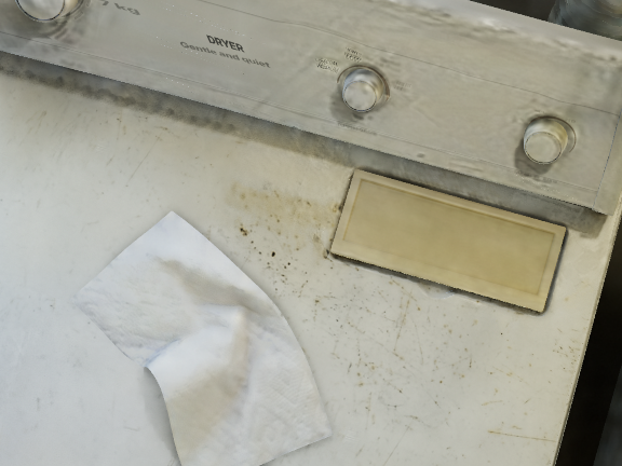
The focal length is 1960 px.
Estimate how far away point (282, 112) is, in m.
1.916
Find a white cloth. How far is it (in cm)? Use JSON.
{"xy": [245, 413], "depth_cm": 193.0}
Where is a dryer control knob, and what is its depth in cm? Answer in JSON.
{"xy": [356, 87], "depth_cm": 186.6}
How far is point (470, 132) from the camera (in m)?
1.887
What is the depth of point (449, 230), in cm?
195.9
